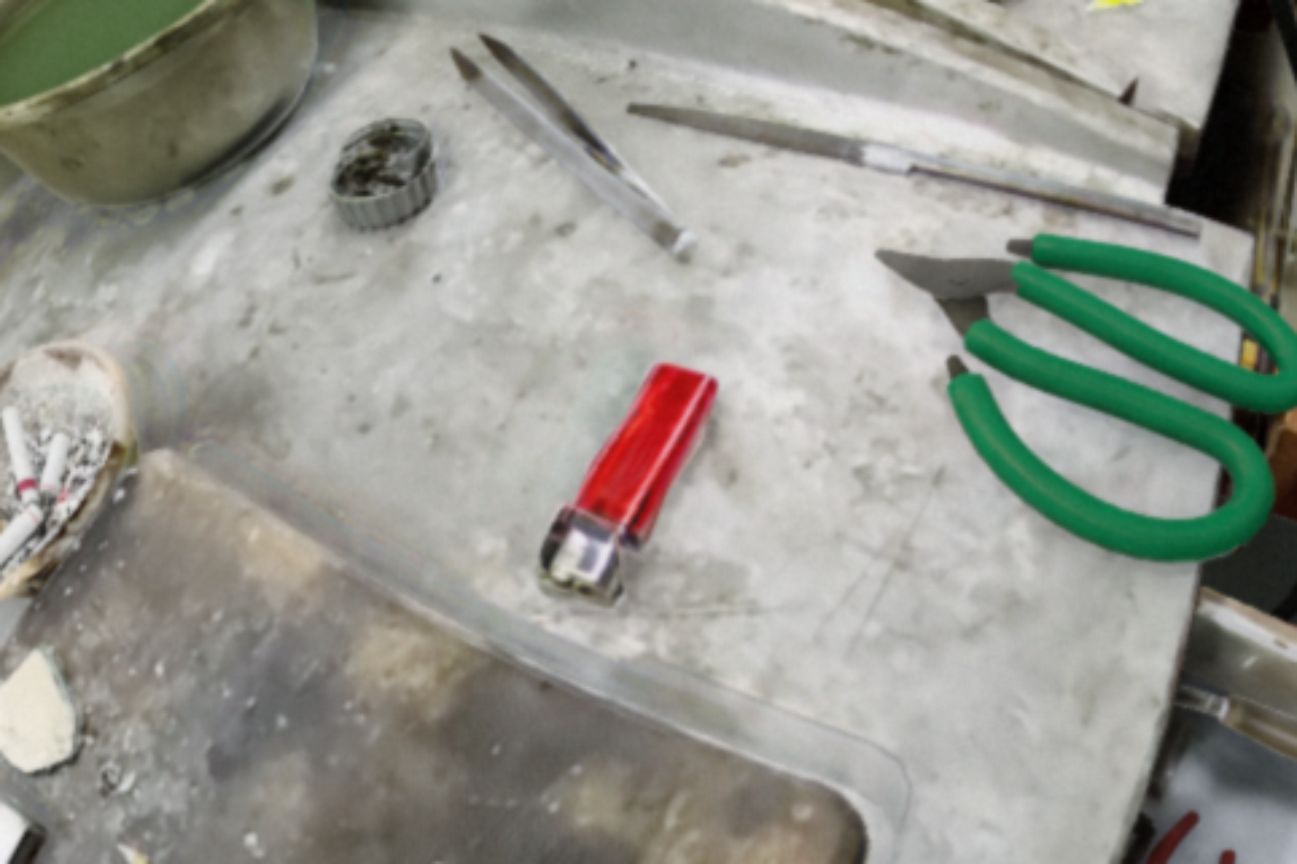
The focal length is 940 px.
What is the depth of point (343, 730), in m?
0.184
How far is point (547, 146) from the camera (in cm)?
33.7
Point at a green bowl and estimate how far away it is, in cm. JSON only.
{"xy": [157, 76], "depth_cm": 30.0}
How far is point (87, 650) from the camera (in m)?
0.197
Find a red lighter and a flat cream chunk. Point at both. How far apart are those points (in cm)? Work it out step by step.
Red lighter: at (647, 437), depth ≈ 25.1 cm
Flat cream chunk: at (47, 730), depth ≈ 17.9 cm
Gap in the image plane ≈ 16.3 cm
Depth gap = 25.1 − 17.9 = 7.2 cm
Distance = √(gap in the image plane² + depth gap²) = √(16.3² + 7.2²) = 17.8 cm
